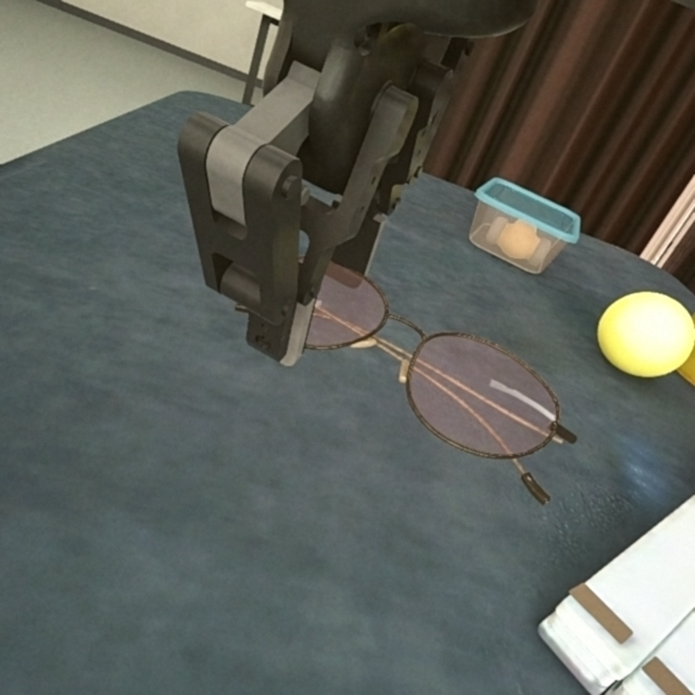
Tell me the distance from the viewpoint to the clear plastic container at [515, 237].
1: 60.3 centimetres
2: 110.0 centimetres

1

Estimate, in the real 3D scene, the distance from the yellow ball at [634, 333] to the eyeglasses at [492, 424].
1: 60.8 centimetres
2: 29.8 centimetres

2

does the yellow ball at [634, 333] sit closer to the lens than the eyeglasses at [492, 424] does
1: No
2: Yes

1

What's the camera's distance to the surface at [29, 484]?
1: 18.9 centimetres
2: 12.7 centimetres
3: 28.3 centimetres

1

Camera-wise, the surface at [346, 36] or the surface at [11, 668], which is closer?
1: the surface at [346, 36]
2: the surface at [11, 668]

1

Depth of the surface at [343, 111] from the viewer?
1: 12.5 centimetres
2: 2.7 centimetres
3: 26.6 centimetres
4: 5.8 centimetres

1

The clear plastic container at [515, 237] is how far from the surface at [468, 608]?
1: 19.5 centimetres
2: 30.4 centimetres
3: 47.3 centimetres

3

